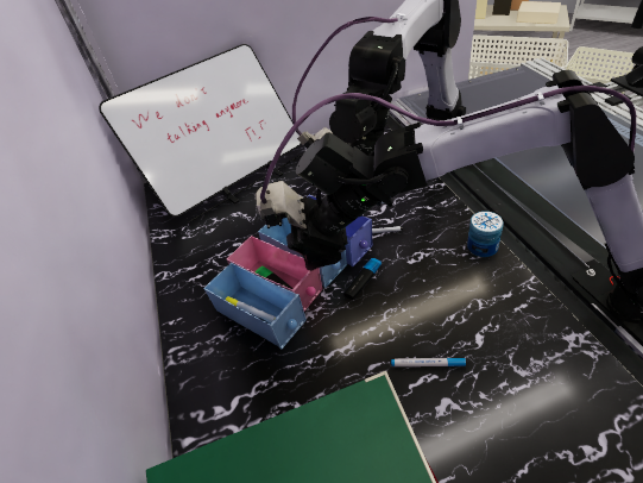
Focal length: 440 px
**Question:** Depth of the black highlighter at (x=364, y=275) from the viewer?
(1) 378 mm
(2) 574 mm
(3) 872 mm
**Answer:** (3)

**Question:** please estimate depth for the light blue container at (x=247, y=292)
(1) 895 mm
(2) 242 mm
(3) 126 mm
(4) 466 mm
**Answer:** (1)

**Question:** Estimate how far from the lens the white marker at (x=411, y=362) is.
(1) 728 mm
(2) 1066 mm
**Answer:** (1)

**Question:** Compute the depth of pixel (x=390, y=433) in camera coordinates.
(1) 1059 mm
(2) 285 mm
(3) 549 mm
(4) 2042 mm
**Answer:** (3)

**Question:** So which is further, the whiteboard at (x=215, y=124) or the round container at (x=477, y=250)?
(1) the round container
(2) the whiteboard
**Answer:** (2)

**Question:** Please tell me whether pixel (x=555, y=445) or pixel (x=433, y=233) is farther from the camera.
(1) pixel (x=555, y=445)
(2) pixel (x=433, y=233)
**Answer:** (2)

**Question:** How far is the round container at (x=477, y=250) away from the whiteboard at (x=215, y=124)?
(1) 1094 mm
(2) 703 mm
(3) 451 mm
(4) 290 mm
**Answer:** (2)

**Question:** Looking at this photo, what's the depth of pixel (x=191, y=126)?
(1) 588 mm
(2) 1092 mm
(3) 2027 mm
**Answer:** (2)

